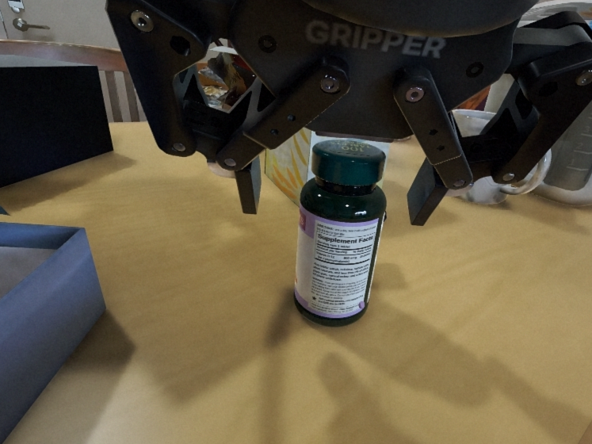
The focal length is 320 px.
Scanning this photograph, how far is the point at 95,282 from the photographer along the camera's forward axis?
0.656 feet

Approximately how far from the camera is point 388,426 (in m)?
0.15

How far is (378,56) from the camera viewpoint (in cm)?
8.8

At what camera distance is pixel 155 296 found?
8.85 inches

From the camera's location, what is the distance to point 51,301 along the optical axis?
0.543ft

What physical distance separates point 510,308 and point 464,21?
9.06 inches

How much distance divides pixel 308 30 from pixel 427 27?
0.04 m

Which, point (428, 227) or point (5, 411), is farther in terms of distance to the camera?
point (428, 227)

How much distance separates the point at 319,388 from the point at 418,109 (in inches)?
5.58

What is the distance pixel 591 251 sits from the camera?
293 mm

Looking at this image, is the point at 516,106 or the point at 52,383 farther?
the point at 52,383

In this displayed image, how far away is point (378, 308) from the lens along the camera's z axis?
217 mm

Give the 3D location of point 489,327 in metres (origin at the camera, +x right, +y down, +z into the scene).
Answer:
(0.129, 0.070, 0.203)

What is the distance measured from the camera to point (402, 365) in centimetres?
17.8

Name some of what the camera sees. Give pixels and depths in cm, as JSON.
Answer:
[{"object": "black box", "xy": [19, 134], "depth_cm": 36.1}, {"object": "bottle", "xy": [336, 223], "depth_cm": 16.5}]

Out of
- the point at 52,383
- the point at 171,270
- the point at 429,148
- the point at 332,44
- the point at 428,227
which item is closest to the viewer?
the point at 332,44

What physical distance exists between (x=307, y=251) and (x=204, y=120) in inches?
3.47

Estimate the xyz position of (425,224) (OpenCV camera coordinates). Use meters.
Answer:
(0.140, 0.003, 0.329)
